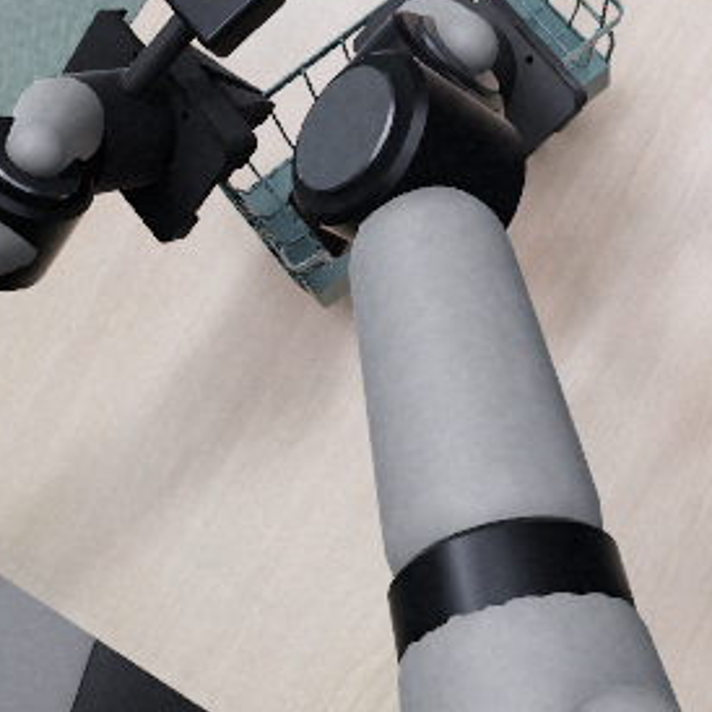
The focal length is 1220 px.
Looking through the camera, the dark gray wire basket at <559, 32> is about 716 mm away.
In camera coordinates, the spot at <102, 697> has a depth of 1246 mm.
From the viewpoint of this photo, the spot at <198, 128> is 570 mm away.
The direct distance between the dark gray wire basket at <559, 32> and the spot at <152, 531> works out to 397 mm.
The camera is separated from the spot at <37, 14> by 1596 mm.
From the lens, the spot at <469, 539> is about 307 mm away.
The range from the camera to the spot at <508, 622> is 293 mm.
The picture puts the spot at <152, 531> at a depth of 779 mm.
